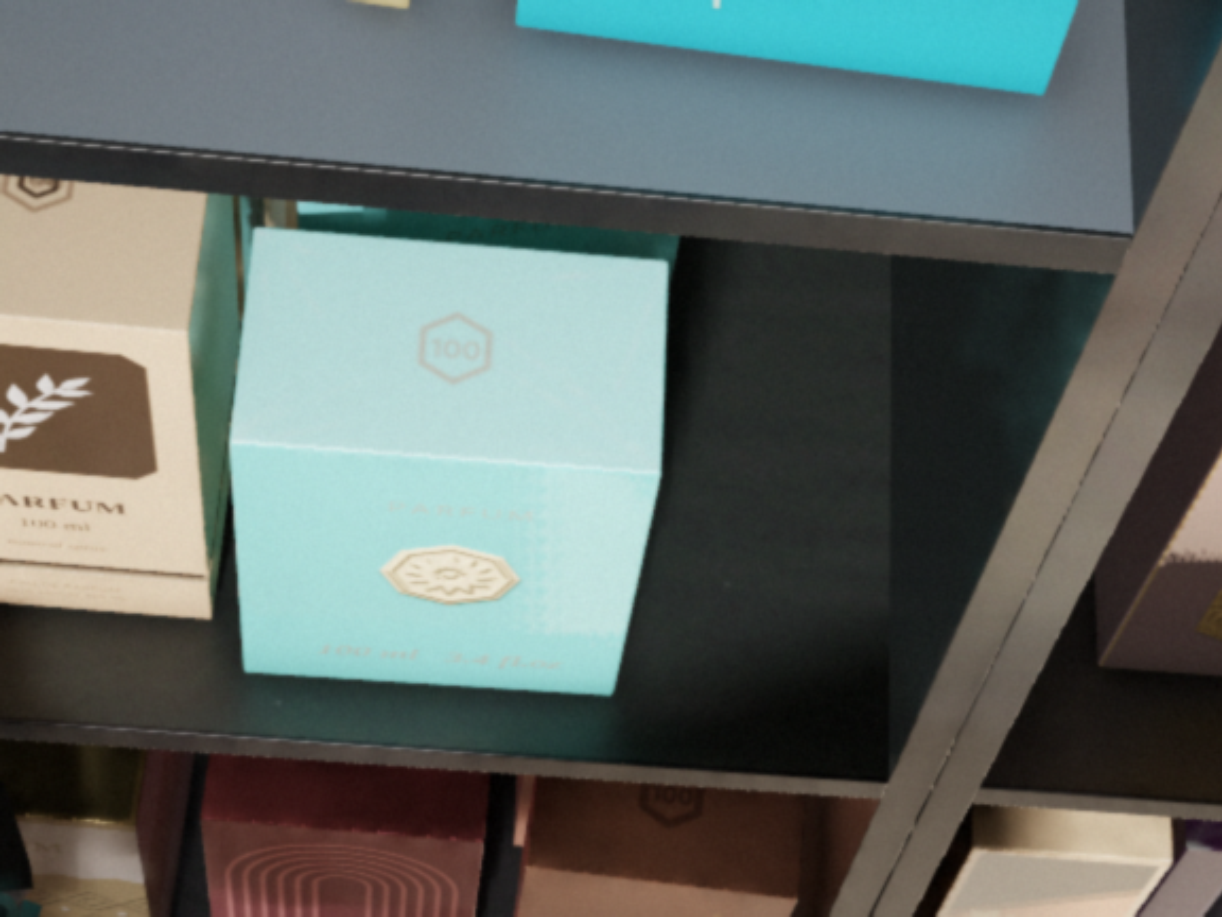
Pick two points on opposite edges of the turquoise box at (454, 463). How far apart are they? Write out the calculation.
Physical size ≈ 9.7 cm
Endpoints: (229, 447), (659, 478)
Size in pixels = √((659 - 229)² + (478 - 447)²) = 431 px
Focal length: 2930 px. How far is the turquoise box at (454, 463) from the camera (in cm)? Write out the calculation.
Depth = focal length · physical size / size in pixels = 2930 · 9.7 / 431 = 65.9 cm
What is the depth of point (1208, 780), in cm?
79.4
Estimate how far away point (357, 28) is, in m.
0.539
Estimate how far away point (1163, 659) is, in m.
0.798
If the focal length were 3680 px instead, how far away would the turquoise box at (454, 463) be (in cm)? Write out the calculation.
Depth = focal length · physical size / size in pixels = 3680 · 9.7 / 431 = 82.8 cm
